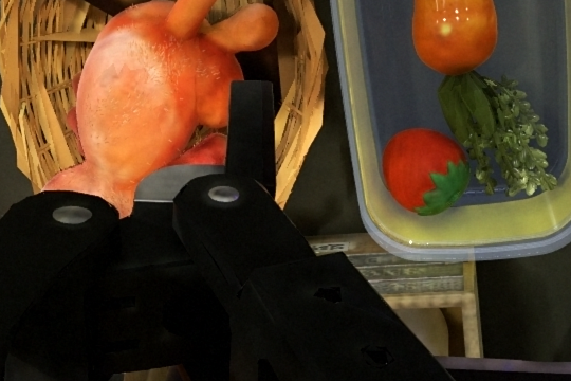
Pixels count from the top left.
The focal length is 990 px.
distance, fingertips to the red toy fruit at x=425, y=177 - 35.1 centimeters
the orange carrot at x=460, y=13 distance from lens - 47.9 centimeters
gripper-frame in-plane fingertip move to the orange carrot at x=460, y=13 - right by 7.6 centimeters / down by 7.9 centimeters
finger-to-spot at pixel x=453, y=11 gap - 33.1 centimeters
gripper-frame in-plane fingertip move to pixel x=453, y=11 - right by 7.2 centimeters / down by 7.9 centimeters
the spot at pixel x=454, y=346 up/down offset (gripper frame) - down by 28.7 centimeters
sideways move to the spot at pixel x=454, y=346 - right by 10.1 centimeters
